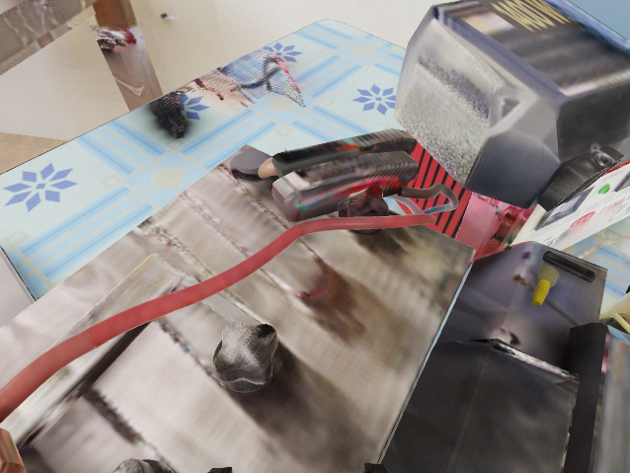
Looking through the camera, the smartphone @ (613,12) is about 260 mm away.
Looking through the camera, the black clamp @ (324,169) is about 152 mm away.
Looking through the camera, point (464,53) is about 240 mm away.
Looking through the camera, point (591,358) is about 148 mm away.
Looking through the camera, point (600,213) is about 369 mm away.
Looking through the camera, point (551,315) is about 188 mm away.
